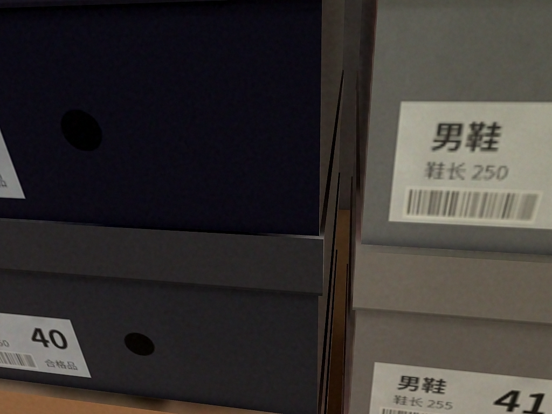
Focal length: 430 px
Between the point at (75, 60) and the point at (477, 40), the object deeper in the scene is the point at (75, 60).
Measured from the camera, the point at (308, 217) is 17.2 centimeters away.
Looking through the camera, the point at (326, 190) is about 21.2 centimeters away.
